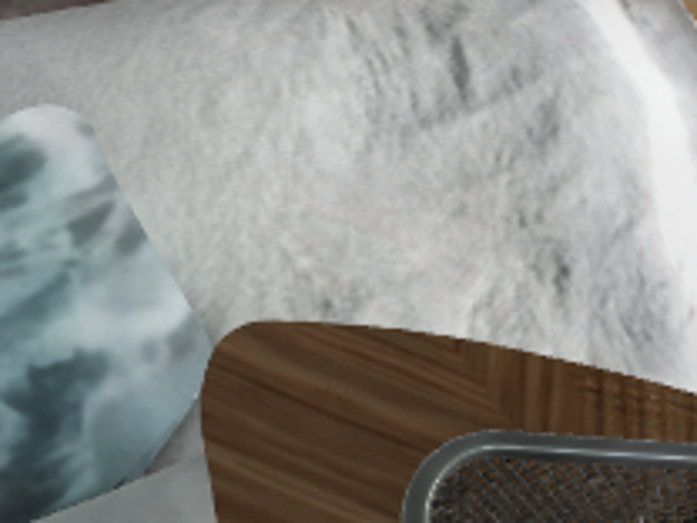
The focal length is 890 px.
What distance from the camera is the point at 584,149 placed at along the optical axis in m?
1.00

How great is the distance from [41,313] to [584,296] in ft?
1.70

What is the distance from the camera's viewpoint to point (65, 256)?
31.81 inches

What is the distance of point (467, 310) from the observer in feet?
2.83

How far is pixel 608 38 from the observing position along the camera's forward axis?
117.5cm

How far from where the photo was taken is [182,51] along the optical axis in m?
1.05

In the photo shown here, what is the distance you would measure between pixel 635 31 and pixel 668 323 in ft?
1.62

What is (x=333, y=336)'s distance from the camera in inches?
11.97

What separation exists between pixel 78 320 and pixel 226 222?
0.602 feet

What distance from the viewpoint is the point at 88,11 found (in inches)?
44.30

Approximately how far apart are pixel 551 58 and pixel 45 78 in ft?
1.95

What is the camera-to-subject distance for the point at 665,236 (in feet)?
3.14

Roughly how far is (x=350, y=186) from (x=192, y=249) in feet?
0.59

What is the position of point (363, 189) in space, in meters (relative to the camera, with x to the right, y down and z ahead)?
(0.019, -0.075, 0.943)

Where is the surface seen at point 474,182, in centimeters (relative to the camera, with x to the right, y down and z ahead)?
(13.8, -8.4, 95.6)

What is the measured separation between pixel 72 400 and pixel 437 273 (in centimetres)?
36.1

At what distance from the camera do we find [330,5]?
3.712 ft

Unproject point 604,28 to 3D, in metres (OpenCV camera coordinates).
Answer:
(0.348, -0.312, 1.193)
